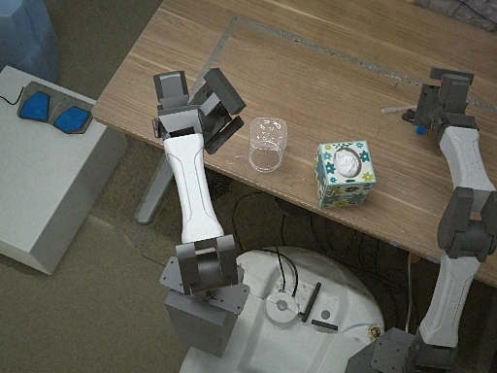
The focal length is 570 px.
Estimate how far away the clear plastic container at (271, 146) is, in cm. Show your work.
Physical size ≈ 8.8 cm
Edge pixels: (248, 142), (285, 147)
Size in pixels = sqrt((285 - 248)^2 + (147 - 142)^2) = 37 px
Distance from the camera = focal length * physical size / size in pixels = 570 * 8.8 / 37 = 135.6 cm
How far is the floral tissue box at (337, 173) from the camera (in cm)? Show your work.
Physical size ≈ 14.5 cm
Edge pixels: (314, 176), (373, 170)
Size in pixels = sqrt((373 - 314)^2 + (176 - 170)^2) = 59 px
Distance from the camera = focal length * physical size / size in pixels = 570 * 14.5 / 59 = 140.1 cm
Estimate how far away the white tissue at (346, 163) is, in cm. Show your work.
Physical size ≈ 6.7 cm
Edge pixels: (333, 157), (358, 169)
Size in pixels = sqrt((358 - 333)^2 + (169 - 157)^2) = 28 px
Distance from the camera = focal length * physical size / size in pixels = 570 * 6.7 / 28 = 136.4 cm
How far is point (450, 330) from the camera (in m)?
1.105
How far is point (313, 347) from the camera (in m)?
1.785
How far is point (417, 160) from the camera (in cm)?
147.3
